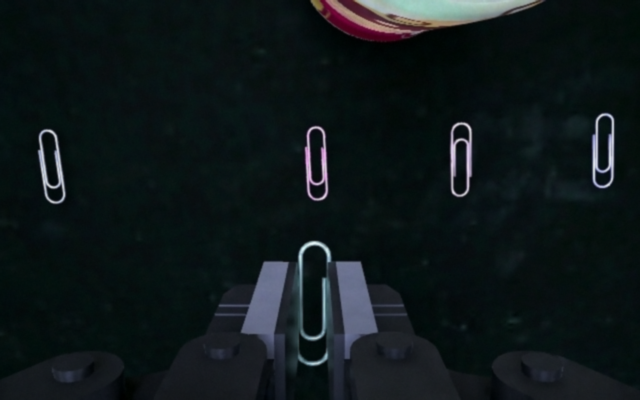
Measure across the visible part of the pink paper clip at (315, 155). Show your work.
Physical size ≈ 2.8 cm
Endpoints: (314, 126), (317, 200)
Size in pixels = √((317 - 314)² + (200 - 126)²) = 74 px
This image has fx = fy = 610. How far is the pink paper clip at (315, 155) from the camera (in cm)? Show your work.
Depth = focal length × physical size / size in pixels = 610 × 2.8 / 74 = 23.1 cm
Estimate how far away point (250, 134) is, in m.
0.226
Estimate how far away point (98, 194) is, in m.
0.230
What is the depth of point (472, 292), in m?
0.240
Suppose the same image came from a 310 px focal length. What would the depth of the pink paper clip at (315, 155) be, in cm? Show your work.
Depth = focal length × physical size / size in pixels = 310 × 2.8 / 74 = 11.7 cm
